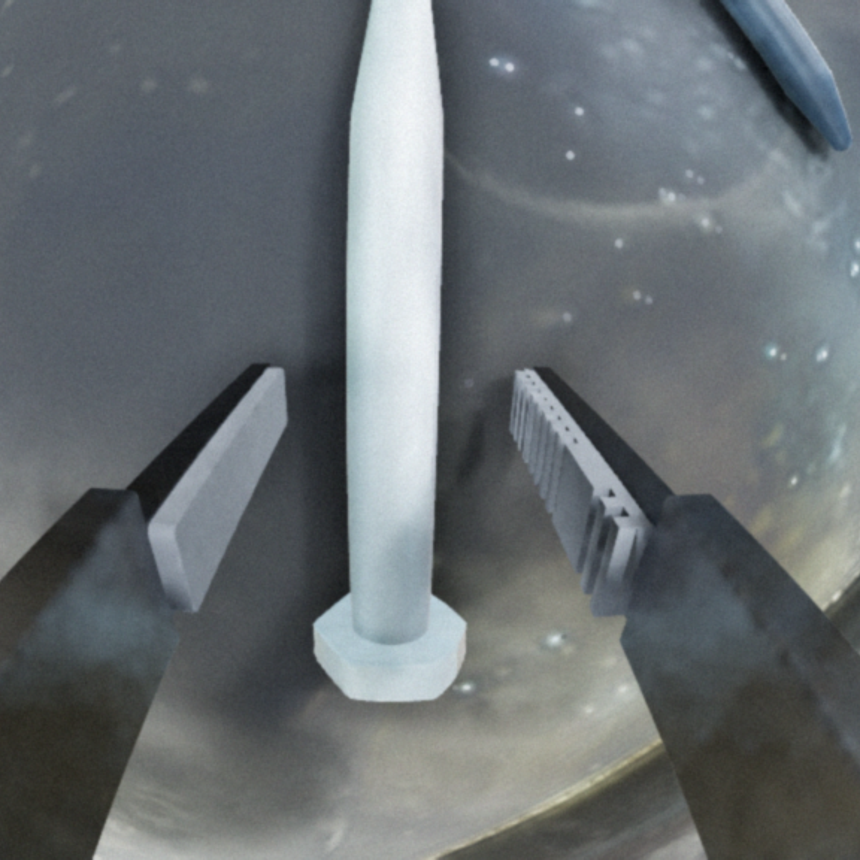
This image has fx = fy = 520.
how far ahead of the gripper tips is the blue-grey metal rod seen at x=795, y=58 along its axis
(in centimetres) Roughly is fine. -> 1 cm
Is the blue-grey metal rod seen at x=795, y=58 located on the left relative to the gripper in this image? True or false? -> False
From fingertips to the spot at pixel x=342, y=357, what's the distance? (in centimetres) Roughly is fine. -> 2 cm
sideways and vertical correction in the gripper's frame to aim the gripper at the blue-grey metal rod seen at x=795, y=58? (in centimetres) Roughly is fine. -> 9 cm to the right, then 8 cm up
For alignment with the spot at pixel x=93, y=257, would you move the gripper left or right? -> Left
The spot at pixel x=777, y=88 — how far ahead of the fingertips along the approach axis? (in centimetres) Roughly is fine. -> 2 cm
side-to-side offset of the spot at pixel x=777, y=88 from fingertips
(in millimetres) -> 97 mm to the right
